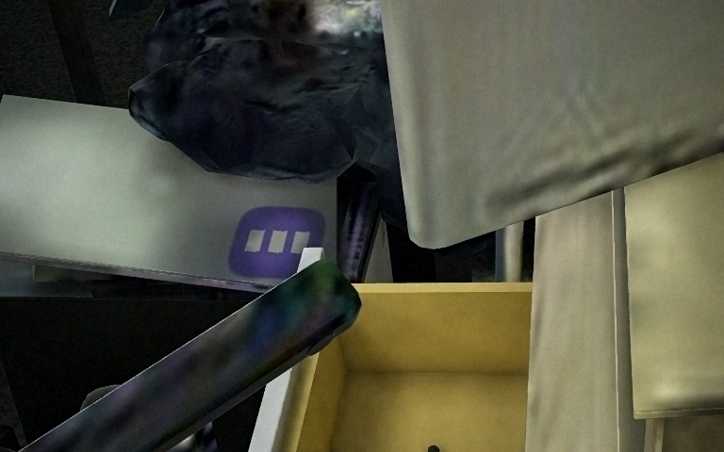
Tell me the distance from the viewpoint to the point at column 114, row 353.
about 135.4 centimetres

Give me the range from the camera to the point at column 564, row 264.
about 106.0 centimetres

Find the depth of the point at column 172, row 312.
about 128.8 centimetres

Which is closer: the point at column 607, row 16, the point at column 108, row 295?
the point at column 607, row 16

Tell me the distance from the viewpoint to the point at column 574, row 296.
about 102.6 centimetres

Tell me the distance from the viewpoint to the point at column 621, row 153.
about 57.5 centimetres

